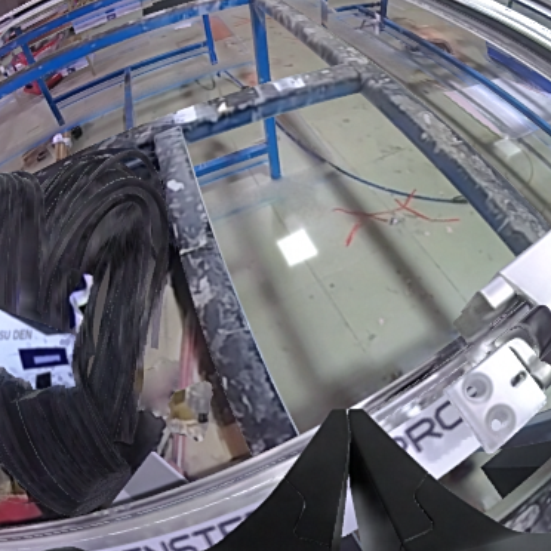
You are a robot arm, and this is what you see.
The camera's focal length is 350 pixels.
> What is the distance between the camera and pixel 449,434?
approximately 6.8 inches
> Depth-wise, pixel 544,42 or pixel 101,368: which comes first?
pixel 101,368
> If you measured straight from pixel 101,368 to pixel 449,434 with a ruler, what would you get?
approximately 12.3 inches
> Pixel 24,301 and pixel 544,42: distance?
approximately 33.7 inches
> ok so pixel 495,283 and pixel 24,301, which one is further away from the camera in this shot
pixel 24,301
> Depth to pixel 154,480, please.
approximately 11.6 inches
